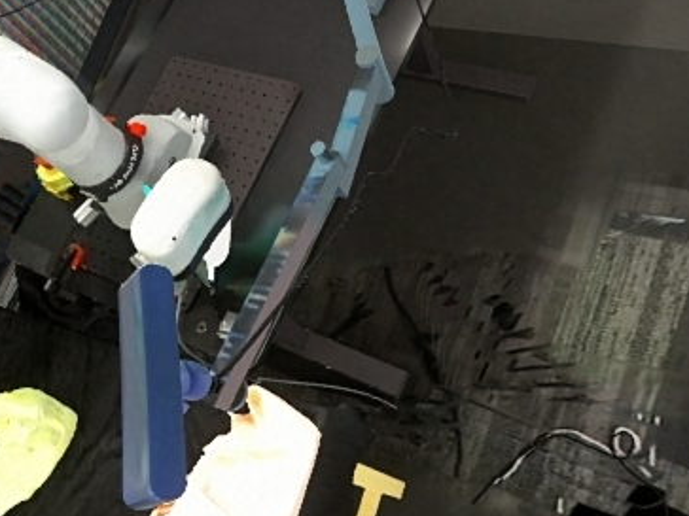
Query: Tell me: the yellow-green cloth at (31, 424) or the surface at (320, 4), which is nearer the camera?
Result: The yellow-green cloth at (31, 424)
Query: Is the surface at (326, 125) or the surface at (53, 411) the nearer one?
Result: The surface at (53, 411)
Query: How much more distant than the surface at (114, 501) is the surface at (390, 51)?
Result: Around 251 mm
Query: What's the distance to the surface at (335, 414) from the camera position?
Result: Around 1014 mm
